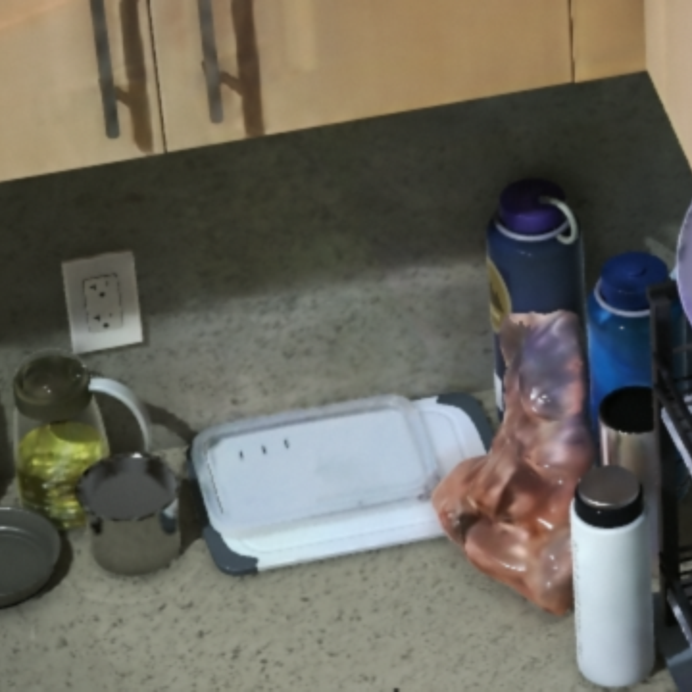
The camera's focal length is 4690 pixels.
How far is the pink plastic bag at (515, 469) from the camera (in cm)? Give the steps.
True span ~ 27.0 cm
Endpoints: (498, 580), (541, 313)
Span in pixels = sqrt((541 - 498)**2 + (580 - 313)**2) = 270 px
Distance from the camera = focal length * true span / span in pixels = 4690 * 27.0 / 270 = 469.0 cm
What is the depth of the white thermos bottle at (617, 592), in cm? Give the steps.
True span ~ 7.1 cm
Endpoints: (574, 594), (651, 591)
Span in pixels = sqrt((651 - 574)**2 + (594 - 591)**2) = 77 px
Distance from the camera = focal length * true span / span in pixels = 4690 * 7.1 / 77 = 432.5 cm
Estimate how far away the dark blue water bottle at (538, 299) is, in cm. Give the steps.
True span ~ 9.2 cm
Endpoints: (490, 303), (584, 297)
Span in pixels = sqrt((584 - 490)**2 + (303 - 297)**2) = 94 px
Distance from the camera = focal length * true span / span in pixels = 4690 * 9.2 / 94 = 459.0 cm
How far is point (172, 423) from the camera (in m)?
4.683
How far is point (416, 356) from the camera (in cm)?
470.5
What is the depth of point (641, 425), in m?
4.416
